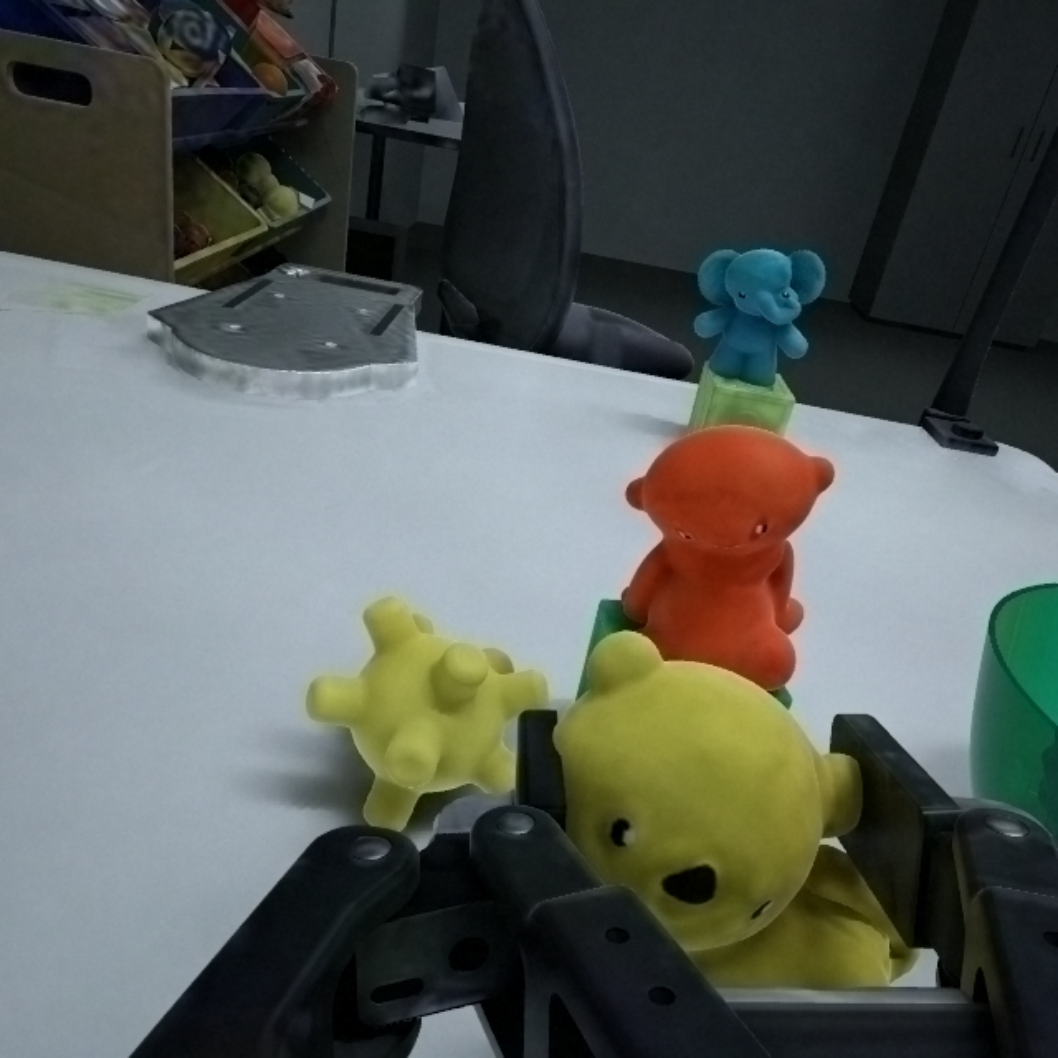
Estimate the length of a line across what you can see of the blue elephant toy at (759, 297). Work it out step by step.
True span ≈ 8.6 cm
Edges: (753, 384), (763, 249)
Span in pixels = √((763 - 753)² + (384 - 249)²) = 135 px
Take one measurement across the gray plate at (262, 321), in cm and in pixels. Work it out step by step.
True span ≈ 18.8 cm
Edges: (147, 321), (416, 339)
Span in pixels = √((416 - 147)² + (339 - 321)²) = 270 px
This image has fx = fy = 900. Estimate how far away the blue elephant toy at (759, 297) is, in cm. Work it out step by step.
Depth = focal length × true span / span in pixels = 900 × 8.6 / 135 = 57.3 cm
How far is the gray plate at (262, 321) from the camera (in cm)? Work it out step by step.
Depth = focal length × true span / span in pixels = 900 × 18.8 / 270 = 62.7 cm
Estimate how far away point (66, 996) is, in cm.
22.2
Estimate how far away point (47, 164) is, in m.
1.050
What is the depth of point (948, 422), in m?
0.756
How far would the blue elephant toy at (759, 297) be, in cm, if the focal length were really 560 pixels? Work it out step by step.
Depth = focal length × true span / span in pixels = 560 × 8.6 / 135 = 35.7 cm
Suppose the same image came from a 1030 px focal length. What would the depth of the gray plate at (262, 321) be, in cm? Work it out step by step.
Depth = focal length × true span / span in pixels = 1030 × 18.8 / 270 = 71.7 cm
